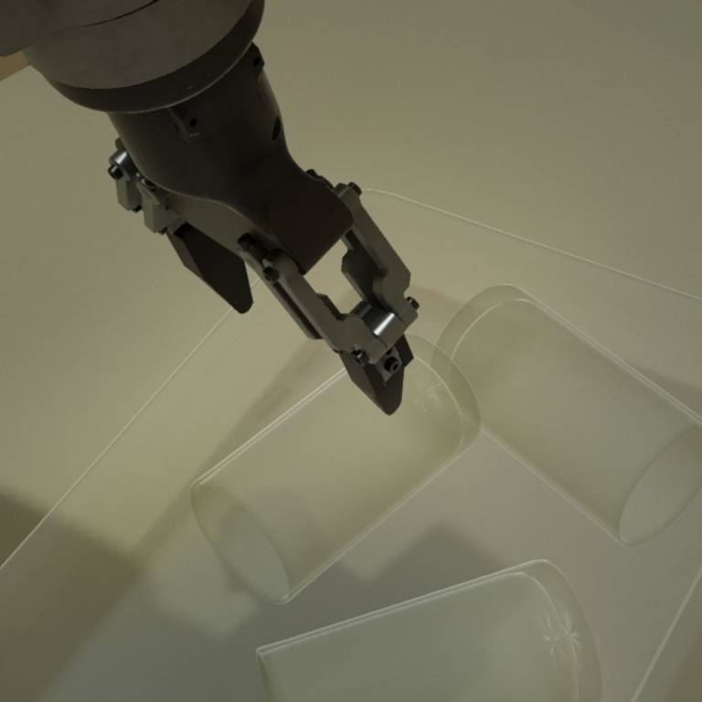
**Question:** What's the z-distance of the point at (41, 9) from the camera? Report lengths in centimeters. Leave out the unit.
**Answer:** 38.0

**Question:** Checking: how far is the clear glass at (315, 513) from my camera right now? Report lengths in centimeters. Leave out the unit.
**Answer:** 60.4

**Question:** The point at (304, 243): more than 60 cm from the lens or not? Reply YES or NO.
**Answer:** NO

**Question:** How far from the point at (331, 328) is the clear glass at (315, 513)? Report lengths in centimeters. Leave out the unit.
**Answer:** 14.0

